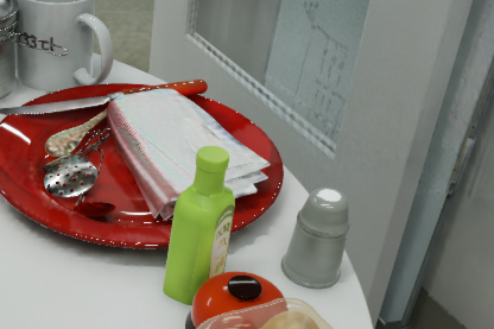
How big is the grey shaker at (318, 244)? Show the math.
Real span ≈ 7.8 cm
Edge pixels: (304, 287), (337, 190)
Span in the image = √((337 - 304)² + (287 - 190)²) = 102 px
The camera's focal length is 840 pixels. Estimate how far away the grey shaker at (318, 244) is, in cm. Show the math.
Distance from the camera = focal length · real span / span in the image = 840 · 7.8 / 102 = 64.2 cm
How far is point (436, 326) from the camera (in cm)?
160.1
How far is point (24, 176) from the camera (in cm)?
70.2
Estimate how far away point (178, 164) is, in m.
0.696
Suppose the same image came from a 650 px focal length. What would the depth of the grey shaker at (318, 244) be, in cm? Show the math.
Distance from the camera = focal length · real span / span in the image = 650 · 7.8 / 102 = 49.7 cm
